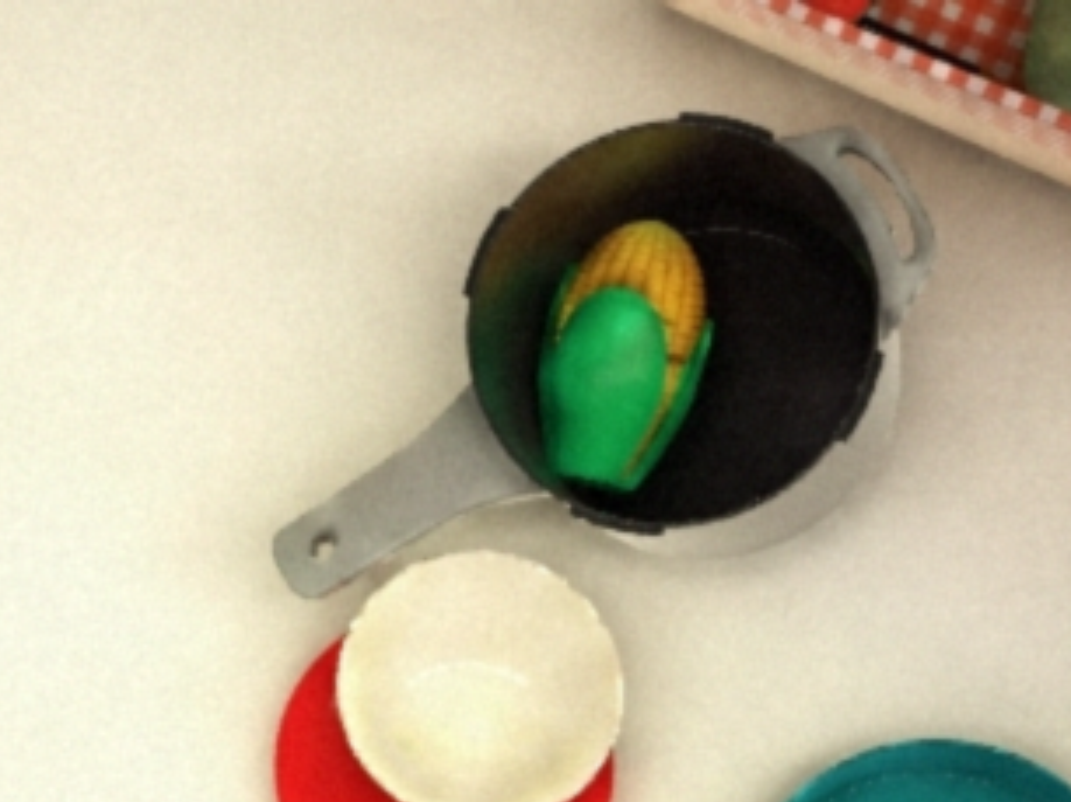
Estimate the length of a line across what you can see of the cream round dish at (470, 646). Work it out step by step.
Actual size ≈ 8.0 cm
Opposite edges: (336, 688), (622, 688)
Size in the image = 622 - 336 = 286 px
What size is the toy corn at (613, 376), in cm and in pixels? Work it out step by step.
Actual size ≈ 7.8 cm
Opposite edges: (578, 482), (664, 224)
Size in the image = √((664 - 578)² + (482 - 224)²) = 272 px
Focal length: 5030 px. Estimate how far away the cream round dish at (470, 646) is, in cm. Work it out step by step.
Depth = focal length × actual size / size in the image = 5030 × 8.0 / 286 = 140.7 cm
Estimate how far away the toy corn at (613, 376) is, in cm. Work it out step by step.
Depth = focal length × actual size / size in the image = 5030 × 7.8 / 272 = 144.2 cm
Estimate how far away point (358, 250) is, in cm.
148.2
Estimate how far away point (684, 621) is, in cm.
145.0
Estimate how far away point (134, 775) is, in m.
1.449
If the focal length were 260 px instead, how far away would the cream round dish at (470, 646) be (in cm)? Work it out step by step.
Depth = focal length × actual size / size in the image = 260 × 8.0 / 286 = 7.3 cm
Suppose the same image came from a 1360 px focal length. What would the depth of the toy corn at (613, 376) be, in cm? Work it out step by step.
Depth = focal length × actual size / size in the image = 1360 × 7.8 / 272 = 39.0 cm
